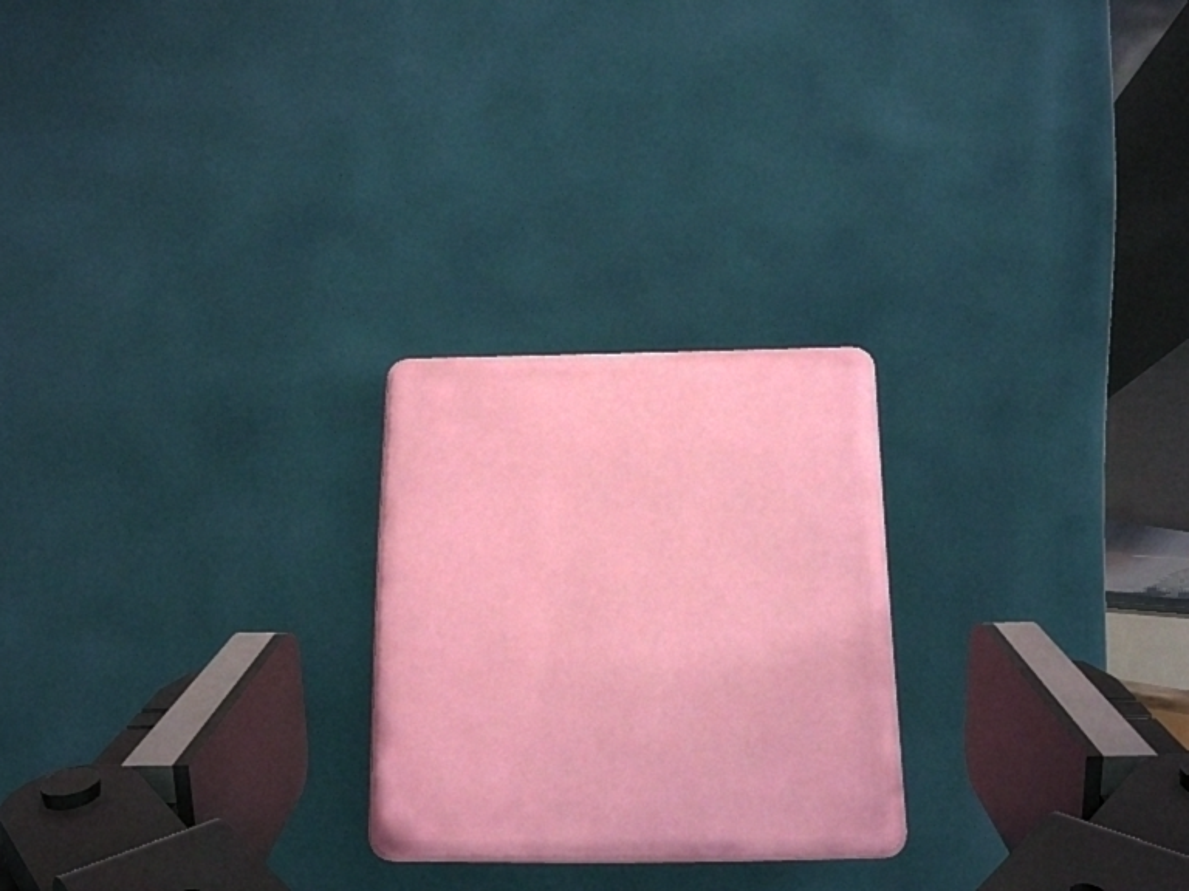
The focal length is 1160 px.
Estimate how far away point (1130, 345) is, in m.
0.433
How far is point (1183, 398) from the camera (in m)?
0.434
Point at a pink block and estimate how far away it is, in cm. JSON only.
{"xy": [654, 621], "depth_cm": 15.4}
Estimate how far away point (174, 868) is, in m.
0.084
